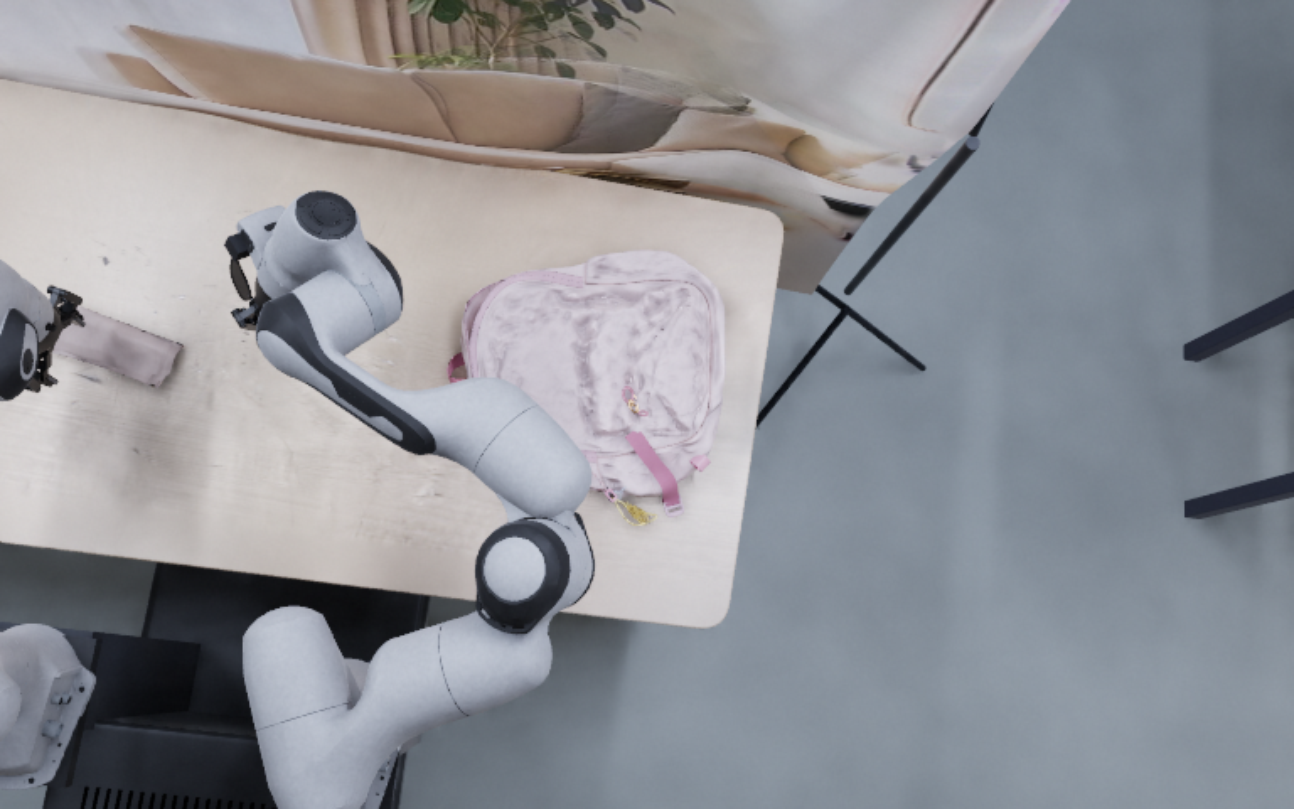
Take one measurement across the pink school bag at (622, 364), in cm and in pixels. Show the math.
Physical span ≈ 39.9 cm
Edge pixels: (510, 276), (715, 437)
Span in the image = √((715 - 510)² + (437 - 276)²) = 261 px
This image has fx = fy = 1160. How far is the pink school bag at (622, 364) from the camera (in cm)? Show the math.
Depth = focal length · physical span / span in the image = 1160 · 39.9 / 261 = 177.3 cm
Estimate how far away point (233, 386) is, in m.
1.782
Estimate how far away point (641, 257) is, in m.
1.847
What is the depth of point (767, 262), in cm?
192.5
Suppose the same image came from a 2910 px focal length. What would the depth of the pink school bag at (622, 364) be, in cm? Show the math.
Depth = focal length · physical span / span in the image = 2910 · 39.9 / 261 = 444.9 cm
